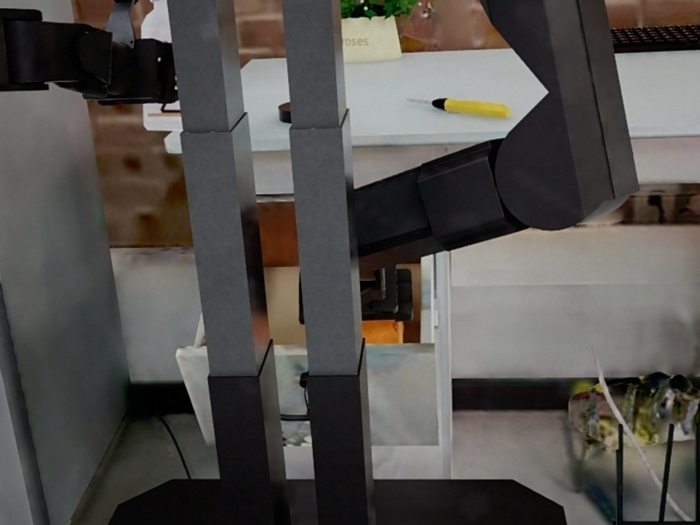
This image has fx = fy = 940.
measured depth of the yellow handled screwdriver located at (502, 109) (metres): 1.21
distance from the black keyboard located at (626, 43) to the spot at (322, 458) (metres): 1.03
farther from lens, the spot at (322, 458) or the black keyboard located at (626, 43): black keyboard located at (626, 43)
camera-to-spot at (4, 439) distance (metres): 1.40
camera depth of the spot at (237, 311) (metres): 0.86
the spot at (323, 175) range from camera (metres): 0.80
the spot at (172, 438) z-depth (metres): 1.90
